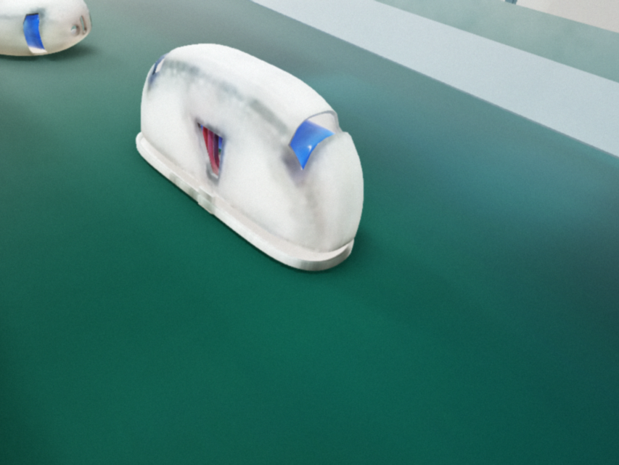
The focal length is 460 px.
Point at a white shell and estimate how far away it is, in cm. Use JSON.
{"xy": [281, 144], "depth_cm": 12.3}
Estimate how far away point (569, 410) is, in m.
0.108
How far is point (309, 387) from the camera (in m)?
0.105
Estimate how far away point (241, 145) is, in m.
0.133
